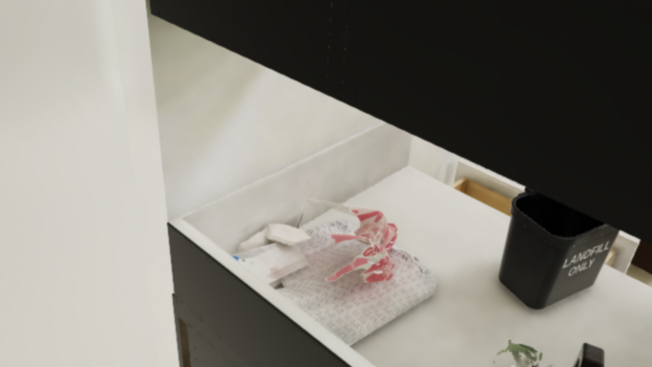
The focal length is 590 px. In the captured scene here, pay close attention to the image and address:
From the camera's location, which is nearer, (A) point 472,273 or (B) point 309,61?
(B) point 309,61

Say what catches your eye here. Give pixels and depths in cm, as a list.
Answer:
- plastic bag [369,247]: 93.1 cm

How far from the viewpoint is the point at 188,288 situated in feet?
3.019

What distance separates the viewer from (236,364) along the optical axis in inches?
35.35

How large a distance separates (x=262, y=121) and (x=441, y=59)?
1.790ft

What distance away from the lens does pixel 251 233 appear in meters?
1.044

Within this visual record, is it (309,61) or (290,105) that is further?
(290,105)

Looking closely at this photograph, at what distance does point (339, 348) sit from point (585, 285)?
545mm

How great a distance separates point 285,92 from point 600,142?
645 millimetres

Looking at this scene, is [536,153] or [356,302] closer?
[536,153]

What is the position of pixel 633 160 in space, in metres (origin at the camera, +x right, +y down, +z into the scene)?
(0.194, -0.015, 0.370)

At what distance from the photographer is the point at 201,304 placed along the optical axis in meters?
0.907

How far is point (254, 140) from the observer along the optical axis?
0.957m

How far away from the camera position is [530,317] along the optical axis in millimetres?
980

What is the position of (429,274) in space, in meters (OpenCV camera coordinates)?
(0.177, 0.157, 1.009)

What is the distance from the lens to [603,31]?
355mm

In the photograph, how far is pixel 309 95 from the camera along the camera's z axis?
39.84 inches

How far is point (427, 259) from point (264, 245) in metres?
0.302
